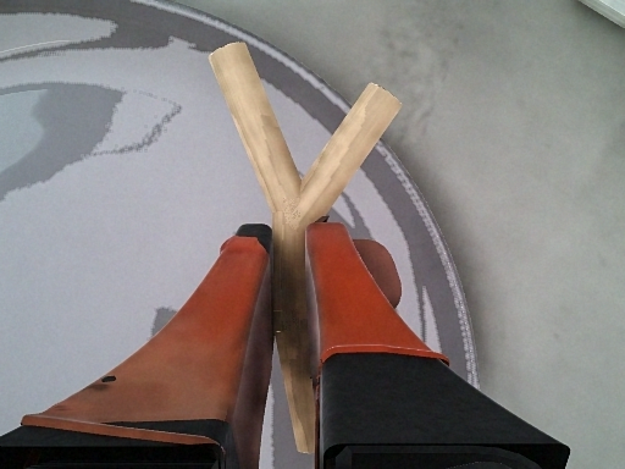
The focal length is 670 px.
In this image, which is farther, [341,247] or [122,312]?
[122,312]

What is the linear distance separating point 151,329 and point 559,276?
0.136 m

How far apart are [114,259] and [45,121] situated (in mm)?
51

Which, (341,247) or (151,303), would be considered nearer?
(341,247)

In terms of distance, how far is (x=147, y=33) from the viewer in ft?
0.694

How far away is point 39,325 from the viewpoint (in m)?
0.220

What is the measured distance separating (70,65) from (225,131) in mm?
55

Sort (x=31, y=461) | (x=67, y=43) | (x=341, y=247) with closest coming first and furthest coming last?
1. (x=31, y=461)
2. (x=341, y=247)
3. (x=67, y=43)

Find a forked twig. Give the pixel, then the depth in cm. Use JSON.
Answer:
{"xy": [348, 150], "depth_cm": 13.1}

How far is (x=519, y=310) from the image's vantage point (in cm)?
22.1

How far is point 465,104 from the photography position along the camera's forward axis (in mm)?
222

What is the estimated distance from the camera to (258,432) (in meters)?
0.113

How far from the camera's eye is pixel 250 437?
10.1 cm

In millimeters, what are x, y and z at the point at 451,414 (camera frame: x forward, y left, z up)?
(74, -15, -20)

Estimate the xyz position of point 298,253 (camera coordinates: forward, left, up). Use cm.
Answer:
(13.1, 0.3, -0.4)

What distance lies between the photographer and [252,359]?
0.102m

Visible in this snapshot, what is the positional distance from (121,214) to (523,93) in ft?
0.456

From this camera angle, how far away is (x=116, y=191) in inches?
8.64
